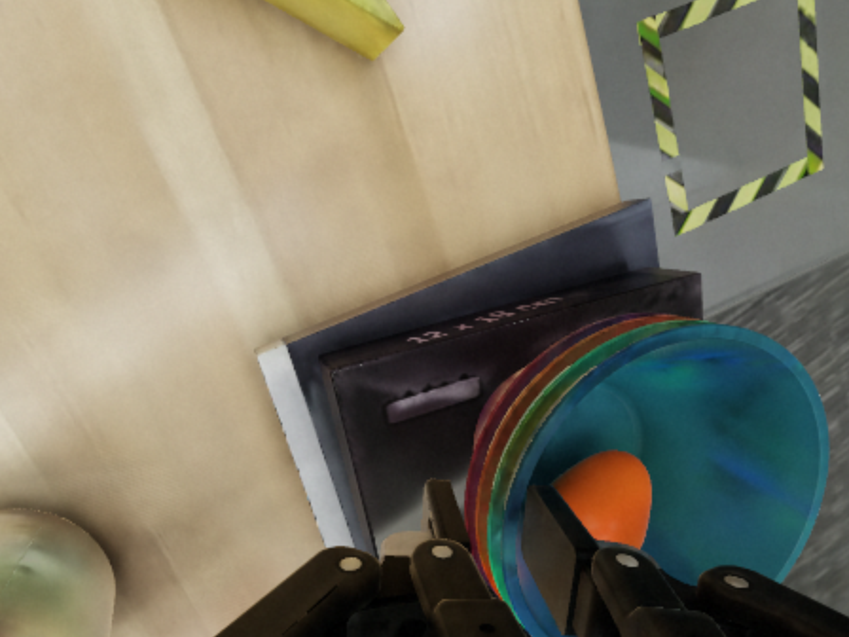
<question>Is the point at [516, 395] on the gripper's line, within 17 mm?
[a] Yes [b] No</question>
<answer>b</answer>
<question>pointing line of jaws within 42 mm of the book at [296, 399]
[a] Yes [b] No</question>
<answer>b</answer>
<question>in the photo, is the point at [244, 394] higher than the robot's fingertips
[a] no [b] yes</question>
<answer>b</answer>
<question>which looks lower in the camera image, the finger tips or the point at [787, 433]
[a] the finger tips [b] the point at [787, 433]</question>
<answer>a</answer>
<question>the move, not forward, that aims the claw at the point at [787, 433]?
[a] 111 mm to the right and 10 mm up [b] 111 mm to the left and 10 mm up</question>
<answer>a</answer>
